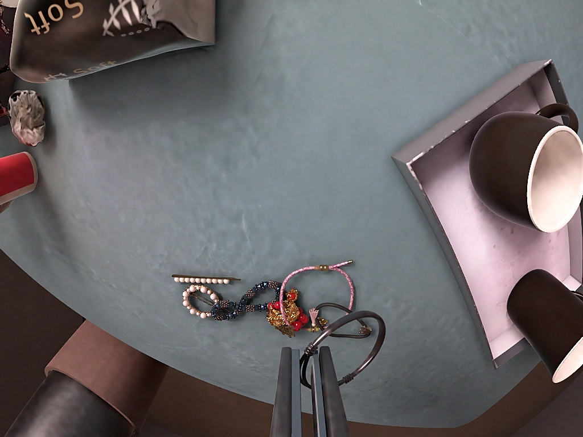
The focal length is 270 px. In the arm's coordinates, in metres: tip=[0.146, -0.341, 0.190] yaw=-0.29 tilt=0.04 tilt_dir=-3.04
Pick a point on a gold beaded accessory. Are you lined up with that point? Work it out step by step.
Gold beaded accessory: pixel (294, 311)
Going straight down, the gripper lands at: (304, 239)
Error right in the picture ~ -0.008 m
Error up in the picture ~ -0.064 m
Picture right, in the arm's axes = (cos(yaw), sin(yaw)) = (cos(-0.29), sin(-0.29)) = (0.958, -0.286)
Picture up, in the arm's axes = (-sin(yaw), cos(yaw)) = (0.286, 0.958)
Move = error right * picture right + error up * picture up = -0.008 * (0.958, -0.286) + (-0.064) * (0.286, 0.958) = (-0.026, -0.059) m
Target = tip + move = (0.146, -0.341) + (-0.026, -0.059) = (0.120, -0.400) m
Length of the move = sqrt((-0.026)**2 + (-0.059)**2) = 0.064 m
Lined up (within 0.02 m)? 0.064 >= 0.02, so no
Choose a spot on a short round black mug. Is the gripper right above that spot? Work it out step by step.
Short round black mug: pixel (505, 155)
Going straight down, the gripper lands at: (304, 239)
Error right in the picture ~ 0.126 m
Error up in the picture ~ 0.085 m
Picture right, in the arm's axes = (cos(yaw), sin(yaw)) = (cos(-0.29), sin(-0.29)) = (0.958, -0.286)
Picture up, in the arm's axes = (-sin(yaw), cos(yaw)) = (0.286, 0.958)
Move = error right * picture right + error up * picture up = 0.126 * (0.958, -0.286) + 0.085 * (0.286, 0.958) = (0.145, 0.045) m
Target = tip + move = (0.146, -0.341) + (0.145, 0.045) = (0.291, -0.296) m
Length of the move = sqrt(0.145**2 + 0.045**2) = 0.152 m
Lined up (within 0.02 m)? 0.152 >= 0.02, so no
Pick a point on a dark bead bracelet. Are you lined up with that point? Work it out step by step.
Dark bead bracelet: pixel (214, 314)
Going straight down, the gripper lands at: (304, 239)
Error right in the picture ~ -0.082 m
Error up in the picture ~ -0.071 m
Picture right, in the arm's axes = (cos(yaw), sin(yaw)) = (cos(-0.29), sin(-0.29)) = (0.958, -0.286)
Picture up, in the arm's axes = (-sin(yaw), cos(yaw)) = (0.286, 0.958)
Move = error right * picture right + error up * picture up = -0.082 * (0.958, -0.286) + (-0.071) * (0.286, 0.958) = (-0.099, -0.045) m
Target = tip + move = (0.146, -0.341) + (-0.099, -0.045) = (0.047, -0.386) m
Length of the move = sqrt((-0.099)**2 + (-0.045)**2) = 0.109 m
Lined up (within 0.02 m)? 0.109 >= 0.02, so no
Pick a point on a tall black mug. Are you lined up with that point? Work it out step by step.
Tall black mug: pixel (542, 304)
Going straight down, the gripper lands at: (304, 239)
Error right in the picture ~ 0.241 m
Error up in the picture ~ -0.050 m
Picture right, in the arm's axes = (cos(yaw), sin(yaw)) = (cos(-0.29), sin(-0.29)) = (0.958, -0.286)
Picture up, in the arm's axes = (-sin(yaw), cos(yaw)) = (0.286, 0.958)
Move = error right * picture right + error up * picture up = 0.241 * (0.958, -0.286) + (-0.050) * (0.286, 0.958) = (0.217, -0.117) m
Target = tip + move = (0.146, -0.341) + (0.217, -0.117) = (0.363, -0.458) m
Length of the move = sqrt(0.217**2 + (-0.117)**2) = 0.247 m
Lined up (within 0.02 m)? 0.247 >= 0.02, so no
